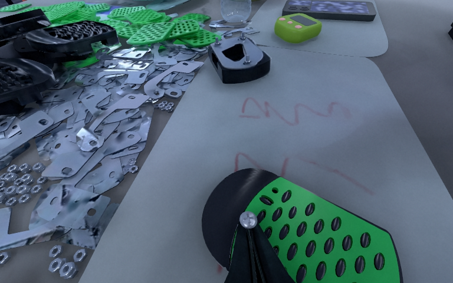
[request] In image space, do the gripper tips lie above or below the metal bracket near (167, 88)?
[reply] below
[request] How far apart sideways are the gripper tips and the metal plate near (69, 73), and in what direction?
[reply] 23.6 cm to the left
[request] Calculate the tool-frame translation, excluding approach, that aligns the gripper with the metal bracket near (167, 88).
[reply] 8.3 cm to the left, then 3.9 cm up
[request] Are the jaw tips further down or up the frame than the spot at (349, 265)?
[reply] up
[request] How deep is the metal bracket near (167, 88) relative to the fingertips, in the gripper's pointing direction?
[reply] about 16.9 cm
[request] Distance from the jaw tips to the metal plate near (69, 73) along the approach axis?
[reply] about 22.1 cm
